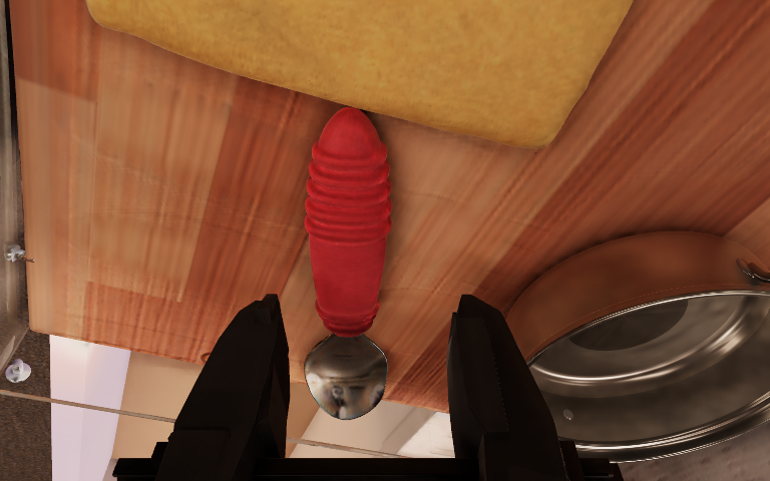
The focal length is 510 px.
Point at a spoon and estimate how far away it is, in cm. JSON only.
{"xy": [342, 190], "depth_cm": 12.6}
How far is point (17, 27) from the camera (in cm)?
10.9
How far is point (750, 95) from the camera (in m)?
0.12
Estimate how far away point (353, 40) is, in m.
0.10
